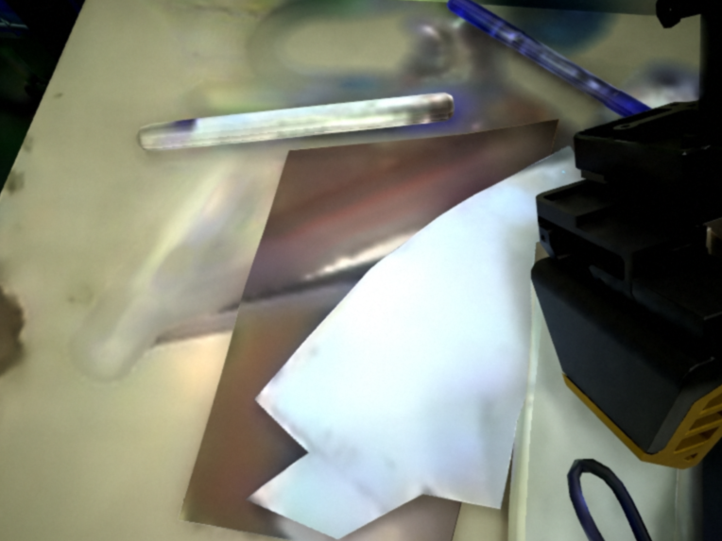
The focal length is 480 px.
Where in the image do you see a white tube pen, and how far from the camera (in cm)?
[283, 128], 23.7 cm

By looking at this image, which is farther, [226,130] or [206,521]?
[226,130]

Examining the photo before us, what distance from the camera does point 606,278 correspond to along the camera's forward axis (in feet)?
0.387

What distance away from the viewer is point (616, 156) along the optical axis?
0.391ft

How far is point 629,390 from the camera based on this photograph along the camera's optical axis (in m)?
0.115

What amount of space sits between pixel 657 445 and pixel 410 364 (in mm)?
88

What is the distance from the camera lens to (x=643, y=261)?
0.107 m

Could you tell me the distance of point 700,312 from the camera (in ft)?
0.301

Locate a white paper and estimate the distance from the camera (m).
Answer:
[407,355], 0.188 m

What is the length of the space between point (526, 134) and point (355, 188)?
0.089 metres

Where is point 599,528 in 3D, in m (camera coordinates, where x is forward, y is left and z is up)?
(0.158, -0.079, -0.086)

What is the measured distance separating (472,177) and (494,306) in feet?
0.235

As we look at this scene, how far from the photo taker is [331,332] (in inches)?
7.83

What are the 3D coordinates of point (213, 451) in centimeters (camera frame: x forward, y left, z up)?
(19.1, 5.9, -7.3)

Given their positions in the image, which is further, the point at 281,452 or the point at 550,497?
the point at 281,452

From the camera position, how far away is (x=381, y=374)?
0.616ft

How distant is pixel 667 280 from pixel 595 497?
94mm

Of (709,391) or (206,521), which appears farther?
(206,521)

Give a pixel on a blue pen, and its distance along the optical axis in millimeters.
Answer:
[526, 45], 248 millimeters

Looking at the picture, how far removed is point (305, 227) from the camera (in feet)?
0.732
